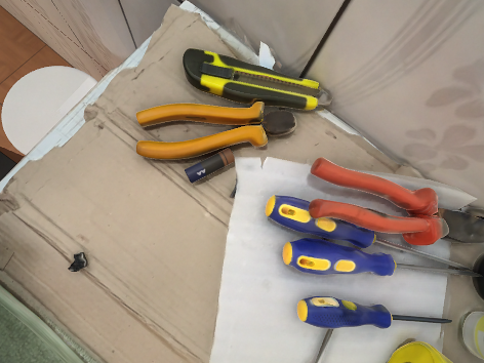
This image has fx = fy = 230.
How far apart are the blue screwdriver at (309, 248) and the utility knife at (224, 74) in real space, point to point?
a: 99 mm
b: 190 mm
b
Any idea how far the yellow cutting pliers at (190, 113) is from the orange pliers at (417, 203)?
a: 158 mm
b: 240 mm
b
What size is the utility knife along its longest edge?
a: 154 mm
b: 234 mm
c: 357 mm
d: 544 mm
a
